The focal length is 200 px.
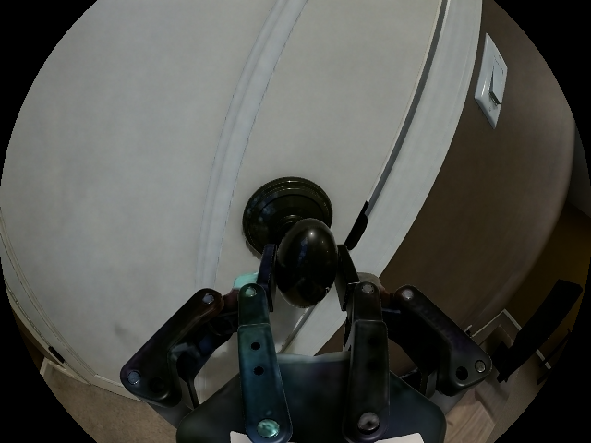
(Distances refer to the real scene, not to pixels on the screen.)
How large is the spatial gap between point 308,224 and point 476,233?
35.7 centimetres

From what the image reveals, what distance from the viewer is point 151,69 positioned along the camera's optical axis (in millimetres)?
87

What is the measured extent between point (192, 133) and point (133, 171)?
0.06 meters

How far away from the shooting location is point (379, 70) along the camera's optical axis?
0.11 meters

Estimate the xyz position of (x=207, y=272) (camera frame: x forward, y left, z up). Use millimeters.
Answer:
(167, 78, -46)

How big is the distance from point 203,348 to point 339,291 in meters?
0.08

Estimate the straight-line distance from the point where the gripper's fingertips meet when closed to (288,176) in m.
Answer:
0.05

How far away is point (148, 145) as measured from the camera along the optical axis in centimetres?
11.2

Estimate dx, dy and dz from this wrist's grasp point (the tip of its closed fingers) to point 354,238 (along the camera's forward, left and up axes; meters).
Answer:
(0.048, -0.046, 0.006)

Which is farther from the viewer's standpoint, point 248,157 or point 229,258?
point 229,258

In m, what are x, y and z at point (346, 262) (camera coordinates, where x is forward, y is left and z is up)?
(0.105, -0.027, -0.022)

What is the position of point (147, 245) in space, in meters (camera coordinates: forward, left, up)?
(0.148, 0.131, -0.022)

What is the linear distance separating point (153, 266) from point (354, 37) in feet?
0.82

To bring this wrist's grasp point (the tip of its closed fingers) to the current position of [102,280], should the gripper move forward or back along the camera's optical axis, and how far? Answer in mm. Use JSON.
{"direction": "forward", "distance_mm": 22}

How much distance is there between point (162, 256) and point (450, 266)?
0.41 meters

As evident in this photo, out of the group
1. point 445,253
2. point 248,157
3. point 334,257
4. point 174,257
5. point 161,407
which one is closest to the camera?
point 161,407

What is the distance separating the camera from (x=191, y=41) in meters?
0.09

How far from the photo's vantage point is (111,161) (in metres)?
0.11

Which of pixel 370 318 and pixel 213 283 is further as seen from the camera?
pixel 213 283

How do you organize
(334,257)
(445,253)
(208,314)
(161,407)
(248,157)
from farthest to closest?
(445,253) → (248,157) → (334,257) → (208,314) → (161,407)

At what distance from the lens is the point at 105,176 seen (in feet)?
0.36

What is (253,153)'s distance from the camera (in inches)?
4.91

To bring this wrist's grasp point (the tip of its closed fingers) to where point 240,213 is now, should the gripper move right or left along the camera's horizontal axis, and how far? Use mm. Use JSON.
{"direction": "left", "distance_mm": 46}

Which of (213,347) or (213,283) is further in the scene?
(213,283)

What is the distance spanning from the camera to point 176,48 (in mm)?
84

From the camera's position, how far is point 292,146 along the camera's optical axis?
128mm

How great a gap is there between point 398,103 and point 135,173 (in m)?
0.21
